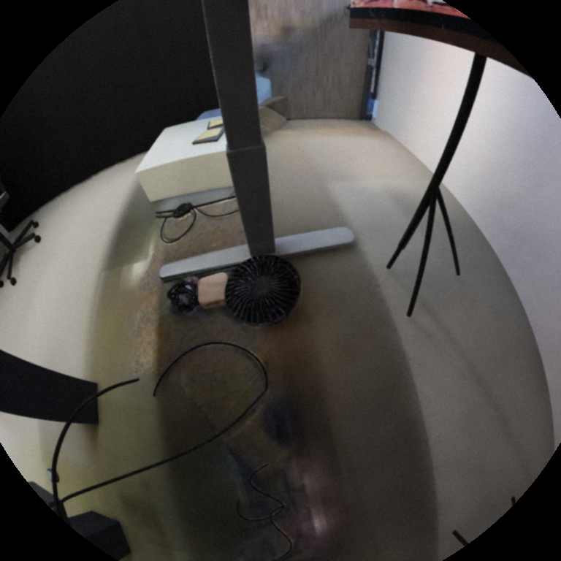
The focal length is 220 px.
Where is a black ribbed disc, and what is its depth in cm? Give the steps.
Position in the image: (262, 294)
Opposite edges: (235, 318), (291, 263)
Span in pixels = sqrt((291 - 235)**2 + (318 - 263)**2) = 78 px
Actual span ~ 20.4 cm
Depth = focal length * actual span / span in pixels = 220 * 20.4 / 78 = 57.5 cm
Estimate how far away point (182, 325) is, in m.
0.610
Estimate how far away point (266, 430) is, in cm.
46.2
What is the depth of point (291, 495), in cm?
36.6
